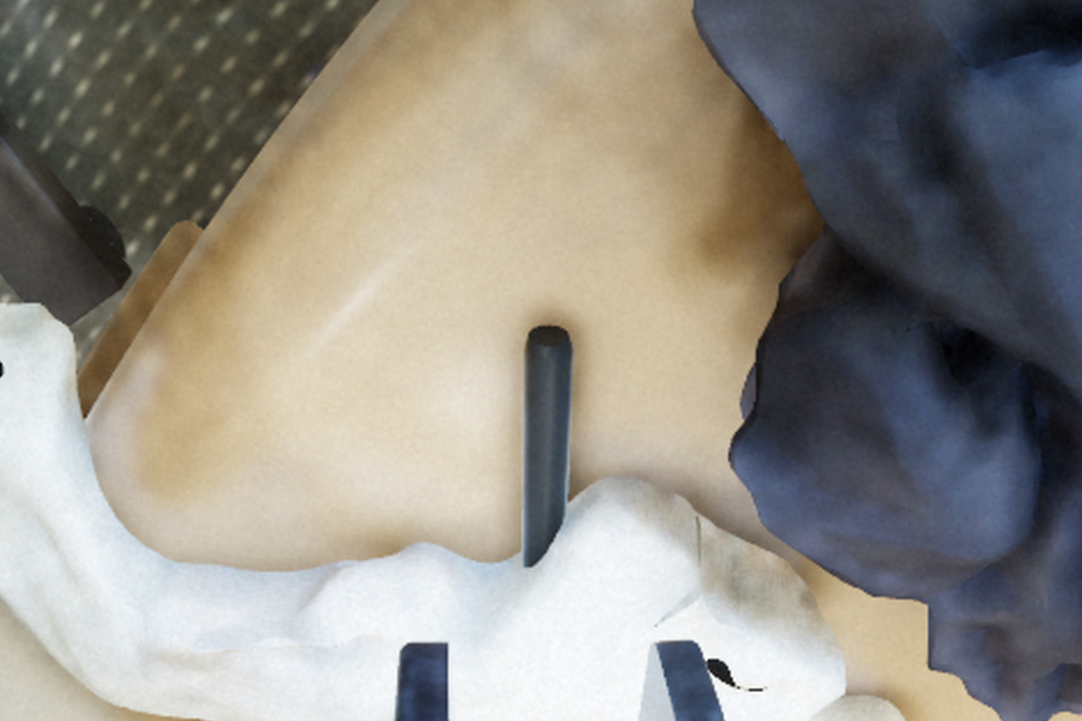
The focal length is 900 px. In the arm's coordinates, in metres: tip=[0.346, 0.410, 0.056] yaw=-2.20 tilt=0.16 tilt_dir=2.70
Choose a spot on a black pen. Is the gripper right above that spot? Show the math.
Black pen: pixel (543, 458)
Spot straight below the gripper: (506, 344)
Error right in the picture ≈ 0.008 m
Error up in the picture ≈ -0.025 m
Picture right, in the arm's axes = (cos(yaw), sin(yaw)) = (cos(-2.20), sin(-2.20)) = (-0.589, -0.808)
Picture up, in the arm's axes = (-sin(yaw), cos(yaw)) = (0.808, -0.589)
Move = error right × picture right + error up × picture up = 0.008 × (-0.589, -0.808) + (-0.025) × (0.808, -0.589) = (-0.025, 0.008) m
Goal = tip + move = (0.346, 0.410) + (-0.025, 0.008) = (0.321, 0.418) m
Distance to move = √((-0.025)² + 0.008²) = 0.026 m
Lined up (within 0.02 m)? 0.026 ≥ 0.02, so no
